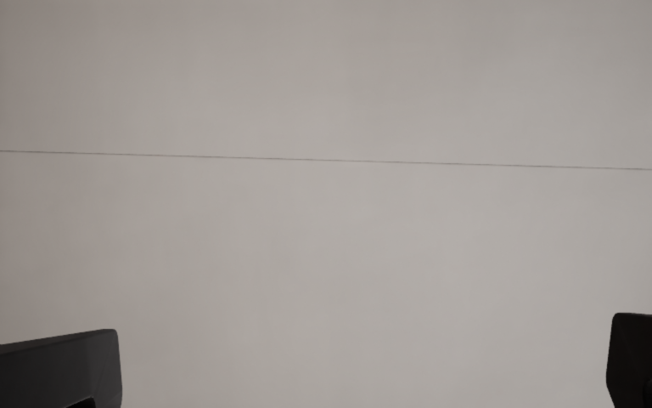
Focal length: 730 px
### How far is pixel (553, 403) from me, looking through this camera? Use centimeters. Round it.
I'd say 51 cm.

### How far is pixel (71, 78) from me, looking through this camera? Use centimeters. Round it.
I'd say 36 cm.

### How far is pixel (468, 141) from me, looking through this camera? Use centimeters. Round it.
I'd say 37 cm.

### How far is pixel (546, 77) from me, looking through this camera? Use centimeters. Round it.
I'd say 35 cm.

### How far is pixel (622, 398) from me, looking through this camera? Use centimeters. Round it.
I'd say 13 cm.

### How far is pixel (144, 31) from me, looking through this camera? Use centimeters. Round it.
I'd say 34 cm.

